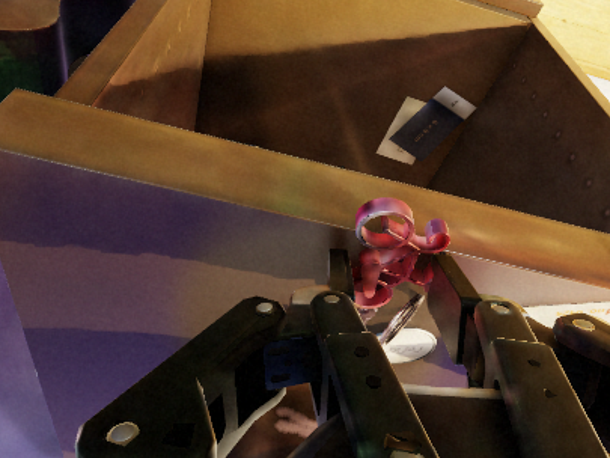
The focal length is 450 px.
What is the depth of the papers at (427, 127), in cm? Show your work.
Actual size ≈ 9.7 cm
Endpoints: (404, 150), (460, 96)
Apparent size = sqrt((460 - 404)^2 + (150 - 96)^2) = 78 px
Distance from the camera = focal length * actual size / apparent size = 450 * 9.7 / 78 = 56.0 cm
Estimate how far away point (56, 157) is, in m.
0.14
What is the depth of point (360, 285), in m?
0.18
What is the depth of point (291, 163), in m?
0.17
